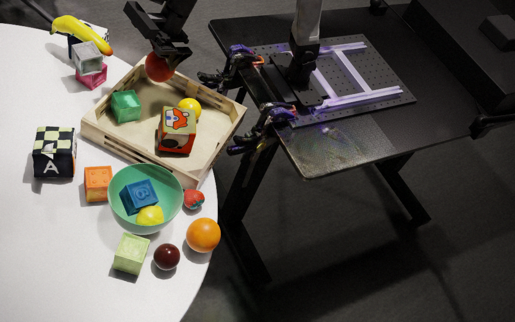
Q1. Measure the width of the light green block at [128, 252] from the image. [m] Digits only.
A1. 0.056

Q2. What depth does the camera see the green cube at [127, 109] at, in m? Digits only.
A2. 1.199

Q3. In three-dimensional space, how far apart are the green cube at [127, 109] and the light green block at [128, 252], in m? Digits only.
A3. 0.377

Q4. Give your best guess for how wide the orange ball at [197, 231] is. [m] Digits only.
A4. 0.071

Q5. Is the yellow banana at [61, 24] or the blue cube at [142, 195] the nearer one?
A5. blue cube

